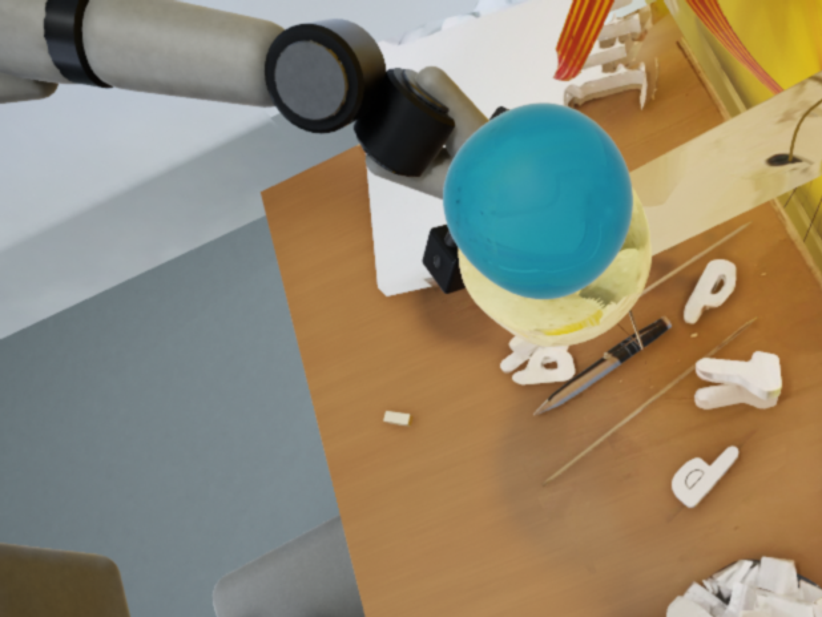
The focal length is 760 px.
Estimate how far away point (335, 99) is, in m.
0.468
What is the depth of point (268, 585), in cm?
123.2
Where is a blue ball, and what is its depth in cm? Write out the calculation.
Position in the image: (527, 190)
Endpoints: (473, 133), (607, 267)
Size in the image = √((607 − 473)² + (267 − 133)²) = 190 px
Physical size ≈ 8.0 cm
Depth = focal length × physical size ÷ size in the image = 760 × 8.0 ÷ 190 = 32.0 cm
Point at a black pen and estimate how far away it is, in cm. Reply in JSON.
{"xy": [627, 351], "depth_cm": 67.2}
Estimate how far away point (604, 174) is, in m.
0.309
